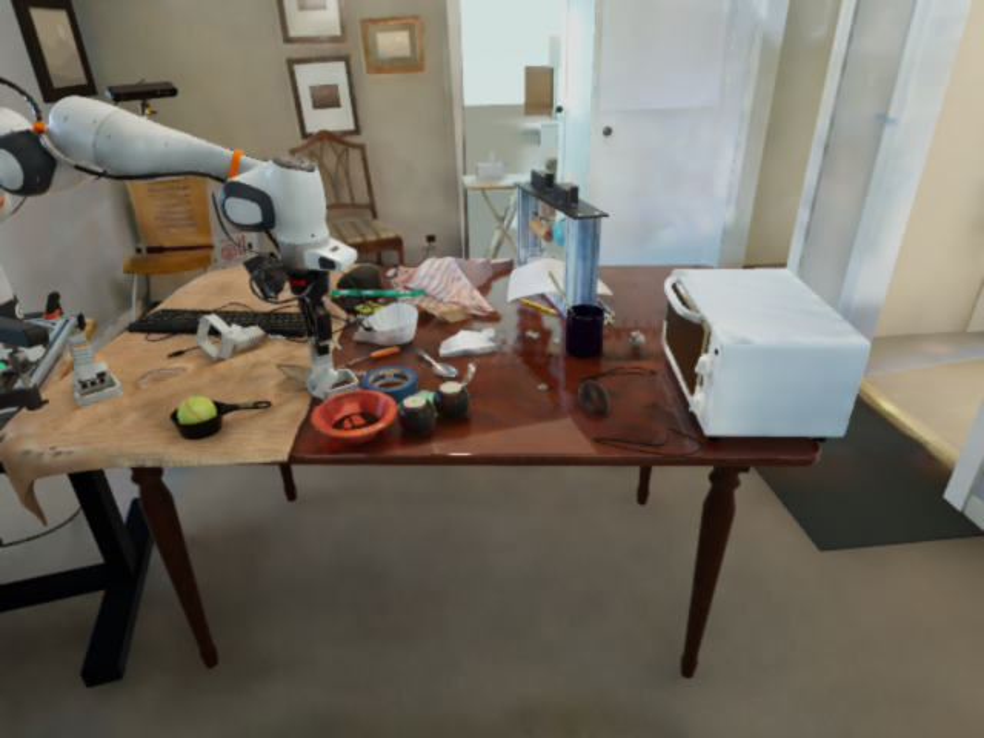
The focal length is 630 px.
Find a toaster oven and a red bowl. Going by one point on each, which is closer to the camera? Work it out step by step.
Toaster oven: at (737, 366), depth ≈ 100.6 cm
Red bowl: at (359, 417), depth ≈ 115.1 cm
Depths: 100.6 < 115.1
Closer: toaster oven
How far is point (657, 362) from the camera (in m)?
1.36
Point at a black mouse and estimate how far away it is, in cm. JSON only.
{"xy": [597, 402], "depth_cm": 117.4}
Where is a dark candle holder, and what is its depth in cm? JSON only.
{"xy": [449, 409], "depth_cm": 114.3}
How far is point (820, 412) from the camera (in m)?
1.04
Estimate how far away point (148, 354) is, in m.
1.43
